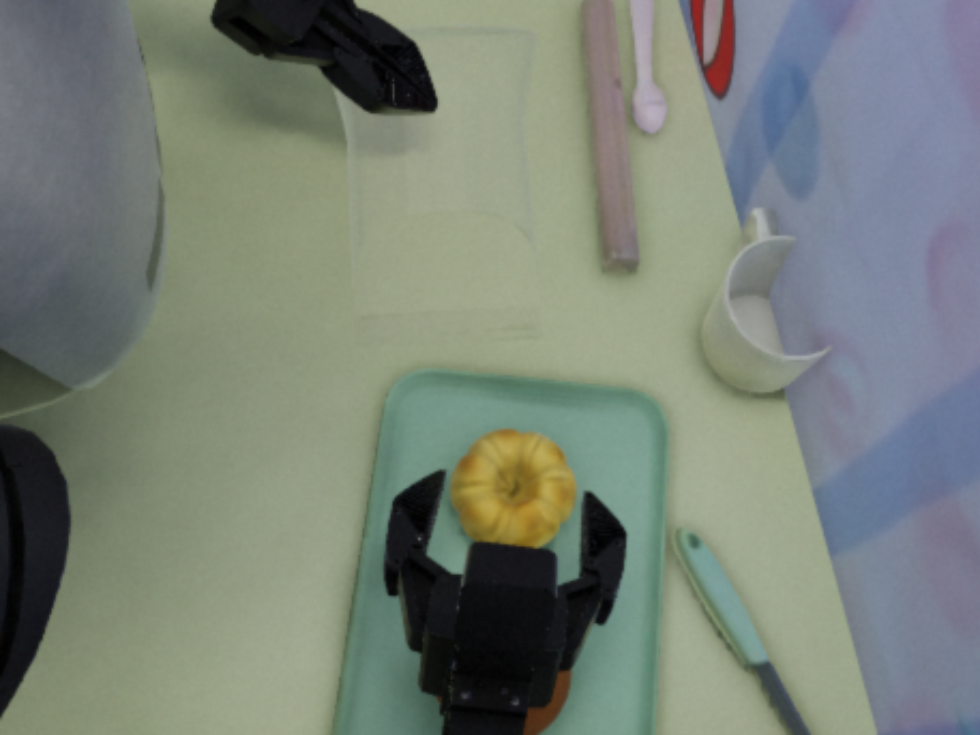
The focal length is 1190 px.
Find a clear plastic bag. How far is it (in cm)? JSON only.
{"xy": [434, 193], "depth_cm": 90.4}
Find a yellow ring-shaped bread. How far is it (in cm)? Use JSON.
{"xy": [500, 500], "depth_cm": 84.8}
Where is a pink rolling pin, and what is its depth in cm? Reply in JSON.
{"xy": [618, 211], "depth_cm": 97.0}
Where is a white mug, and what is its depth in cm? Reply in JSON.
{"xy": [745, 296], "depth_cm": 98.8}
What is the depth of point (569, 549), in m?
0.891
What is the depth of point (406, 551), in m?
0.726
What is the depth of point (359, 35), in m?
0.869
